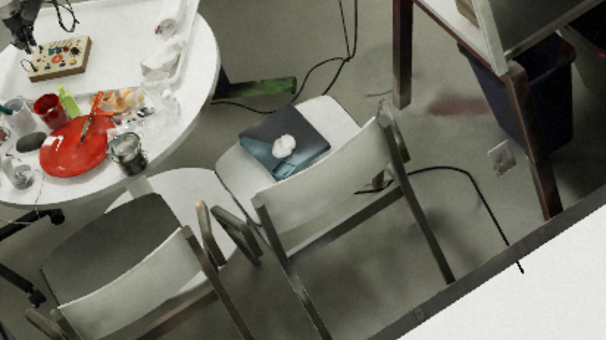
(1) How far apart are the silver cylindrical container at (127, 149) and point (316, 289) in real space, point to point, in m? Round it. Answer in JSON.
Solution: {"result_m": 0.9}
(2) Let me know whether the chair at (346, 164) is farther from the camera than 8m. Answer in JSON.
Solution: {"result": false}
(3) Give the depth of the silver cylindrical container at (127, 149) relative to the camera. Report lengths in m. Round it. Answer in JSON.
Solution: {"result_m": 4.2}
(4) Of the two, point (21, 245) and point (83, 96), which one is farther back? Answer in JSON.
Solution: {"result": "point (21, 245)"}
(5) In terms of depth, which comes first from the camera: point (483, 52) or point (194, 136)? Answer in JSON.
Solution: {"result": "point (483, 52)"}
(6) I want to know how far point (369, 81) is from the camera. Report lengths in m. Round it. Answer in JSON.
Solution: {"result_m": 5.2}
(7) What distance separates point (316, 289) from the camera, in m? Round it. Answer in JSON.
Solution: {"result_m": 4.6}
